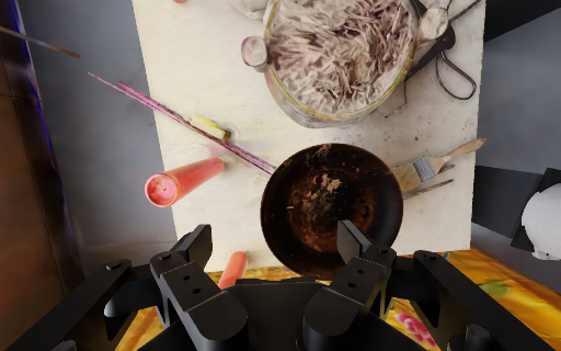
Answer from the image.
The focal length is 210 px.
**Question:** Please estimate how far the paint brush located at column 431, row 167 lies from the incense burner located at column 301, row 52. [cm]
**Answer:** 33.1

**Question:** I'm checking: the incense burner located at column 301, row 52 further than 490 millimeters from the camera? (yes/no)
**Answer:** No.

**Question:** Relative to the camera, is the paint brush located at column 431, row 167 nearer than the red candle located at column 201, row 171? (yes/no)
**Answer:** No.

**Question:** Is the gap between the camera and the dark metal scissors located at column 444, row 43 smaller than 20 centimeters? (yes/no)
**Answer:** No.

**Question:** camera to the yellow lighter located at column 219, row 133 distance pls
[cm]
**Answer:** 39.4

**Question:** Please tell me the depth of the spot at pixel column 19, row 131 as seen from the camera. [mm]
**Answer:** 794

